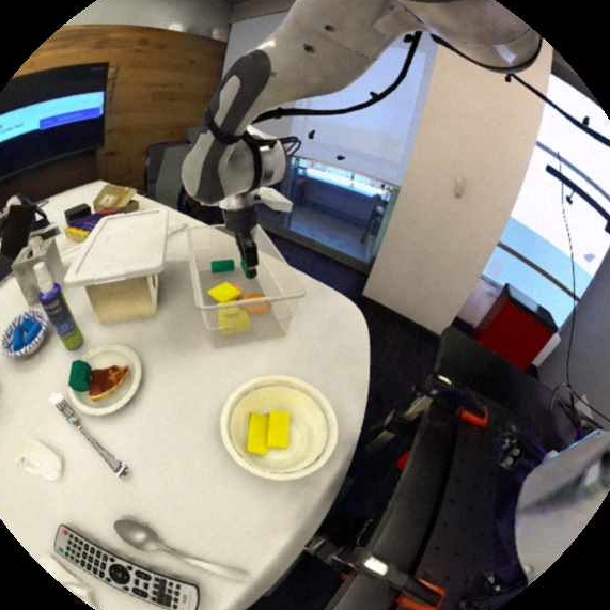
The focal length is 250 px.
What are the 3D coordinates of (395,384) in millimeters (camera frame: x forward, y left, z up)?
(1395, -549, -473)

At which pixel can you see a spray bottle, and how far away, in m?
[55, 300], 0.279 m

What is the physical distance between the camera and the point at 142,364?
37.9cm

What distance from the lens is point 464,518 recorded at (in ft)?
0.47

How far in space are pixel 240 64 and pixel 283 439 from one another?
1.538 ft

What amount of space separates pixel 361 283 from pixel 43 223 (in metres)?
2.37

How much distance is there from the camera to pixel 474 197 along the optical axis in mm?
1150

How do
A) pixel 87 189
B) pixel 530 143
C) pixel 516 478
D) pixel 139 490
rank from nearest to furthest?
1. pixel 516 478
2. pixel 139 490
3. pixel 530 143
4. pixel 87 189

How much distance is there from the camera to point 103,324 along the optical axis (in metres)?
0.42

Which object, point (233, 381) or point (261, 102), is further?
point (233, 381)

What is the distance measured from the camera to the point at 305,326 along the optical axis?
544 millimetres

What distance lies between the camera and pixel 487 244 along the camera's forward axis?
1.23 meters

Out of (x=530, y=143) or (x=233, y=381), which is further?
(x=530, y=143)

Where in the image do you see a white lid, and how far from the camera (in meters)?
[130, 241], 0.423 meters

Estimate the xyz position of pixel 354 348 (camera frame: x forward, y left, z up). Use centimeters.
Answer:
(51.8, -10.4, -9.2)

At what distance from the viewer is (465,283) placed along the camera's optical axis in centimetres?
142.2

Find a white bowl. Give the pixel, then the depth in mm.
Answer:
[313,408], 351 mm

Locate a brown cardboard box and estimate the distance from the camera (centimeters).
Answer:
(108, 197), 83.9 centimeters

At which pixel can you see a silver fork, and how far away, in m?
(122,472), 0.228 m

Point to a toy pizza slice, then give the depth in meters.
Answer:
(97, 390), 0.296 meters

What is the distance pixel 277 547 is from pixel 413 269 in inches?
65.65

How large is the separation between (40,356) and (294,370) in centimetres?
55.0

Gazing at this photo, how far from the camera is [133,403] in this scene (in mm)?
319
